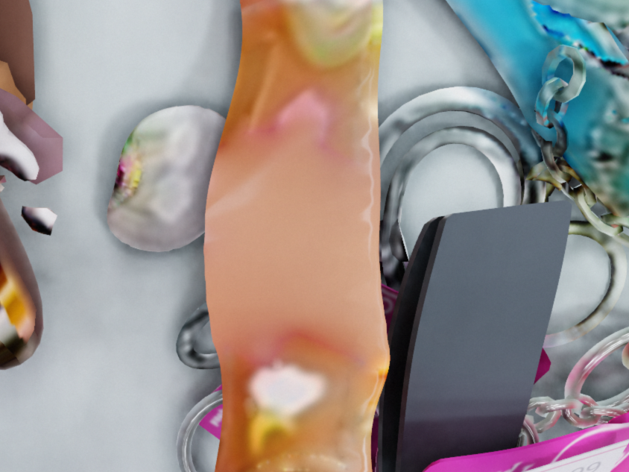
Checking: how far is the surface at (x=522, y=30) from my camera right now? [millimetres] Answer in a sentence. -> I'd say 133 mm.
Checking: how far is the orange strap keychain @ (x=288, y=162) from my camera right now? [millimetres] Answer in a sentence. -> I'd say 123 mm.
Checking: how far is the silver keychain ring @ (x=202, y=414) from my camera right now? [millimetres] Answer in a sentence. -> I'd say 156 mm.
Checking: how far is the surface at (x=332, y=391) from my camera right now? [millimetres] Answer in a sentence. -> I'd say 119 mm.
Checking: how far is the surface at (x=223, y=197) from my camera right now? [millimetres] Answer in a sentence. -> I'd say 125 mm.
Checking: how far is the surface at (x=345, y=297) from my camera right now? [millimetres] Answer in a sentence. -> I'd say 120 mm.
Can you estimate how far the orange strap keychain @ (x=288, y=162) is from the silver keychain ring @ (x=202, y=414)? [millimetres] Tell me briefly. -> Around 57 mm, point to point.
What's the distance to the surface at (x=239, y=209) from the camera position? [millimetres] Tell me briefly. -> Looks like 124 mm.
